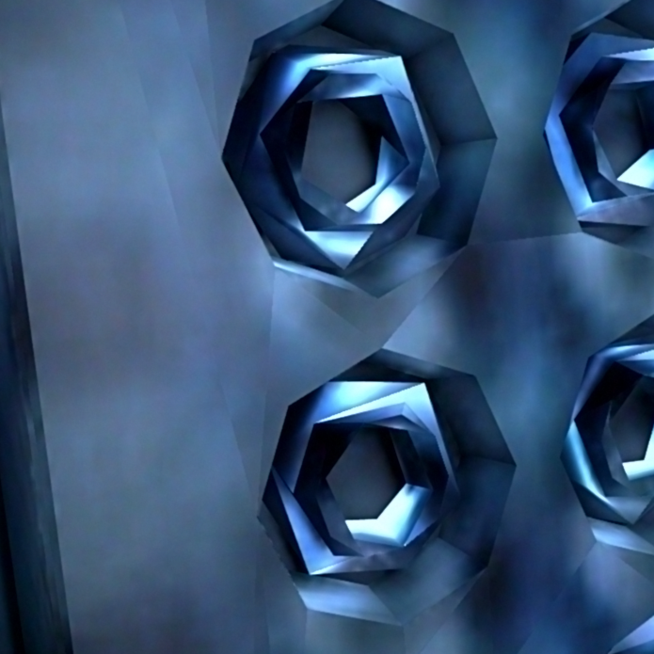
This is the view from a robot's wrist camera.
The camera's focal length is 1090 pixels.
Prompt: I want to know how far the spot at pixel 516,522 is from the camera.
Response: Roughly 6.7 cm.

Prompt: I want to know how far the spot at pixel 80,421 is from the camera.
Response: Roughly 5.6 cm.

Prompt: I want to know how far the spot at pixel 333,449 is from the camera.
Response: Roughly 6.3 cm.

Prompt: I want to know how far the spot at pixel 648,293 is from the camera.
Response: Roughly 6.9 cm.

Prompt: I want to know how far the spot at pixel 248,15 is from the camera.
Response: Roughly 5.8 cm.

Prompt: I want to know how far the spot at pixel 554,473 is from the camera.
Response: Roughly 6.8 cm.

